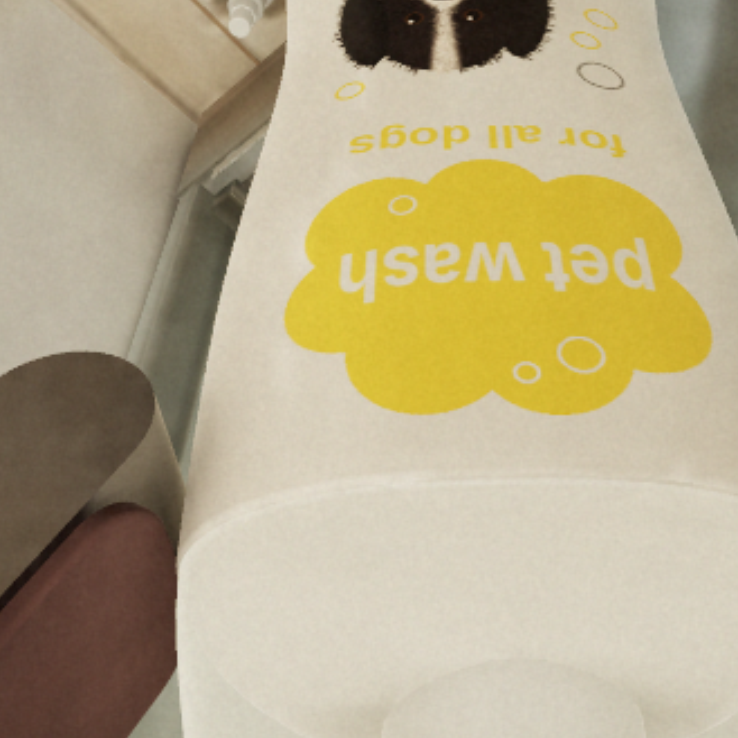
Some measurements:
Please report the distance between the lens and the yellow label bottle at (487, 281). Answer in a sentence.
Along the camera's viewing axis, the yellow label bottle at (487, 281) is 12.6 centimeters out.
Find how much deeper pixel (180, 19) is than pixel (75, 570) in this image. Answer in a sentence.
Along the optical axis, pixel (180, 19) is offset behind pixel (75, 570) by 70.9 centimeters.
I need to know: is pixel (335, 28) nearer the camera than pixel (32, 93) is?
Yes.
